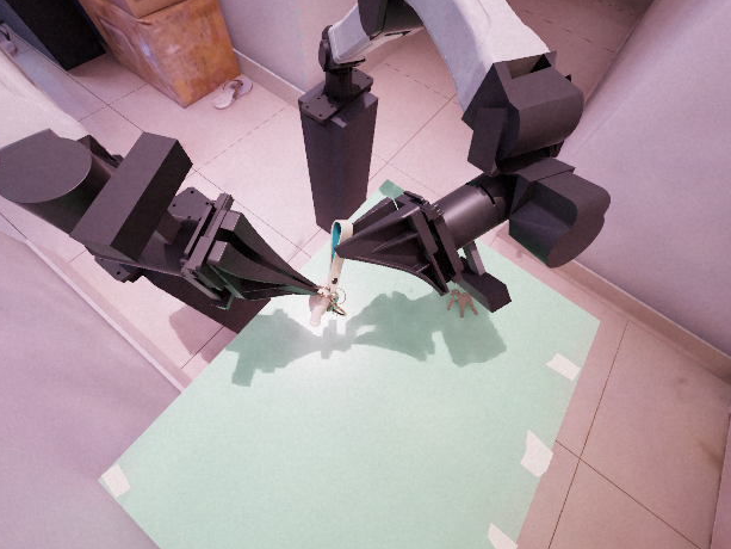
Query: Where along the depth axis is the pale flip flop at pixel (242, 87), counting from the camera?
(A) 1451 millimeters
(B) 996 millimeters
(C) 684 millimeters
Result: A
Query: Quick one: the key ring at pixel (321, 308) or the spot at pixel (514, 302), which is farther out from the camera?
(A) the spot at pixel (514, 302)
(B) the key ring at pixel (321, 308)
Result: A
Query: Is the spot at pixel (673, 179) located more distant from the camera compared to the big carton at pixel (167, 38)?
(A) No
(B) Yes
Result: A
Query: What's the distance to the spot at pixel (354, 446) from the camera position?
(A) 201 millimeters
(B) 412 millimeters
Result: B
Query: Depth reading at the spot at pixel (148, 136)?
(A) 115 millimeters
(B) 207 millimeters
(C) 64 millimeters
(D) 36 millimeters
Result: B
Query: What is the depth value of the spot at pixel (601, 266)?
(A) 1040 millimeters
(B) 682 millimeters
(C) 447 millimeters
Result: A
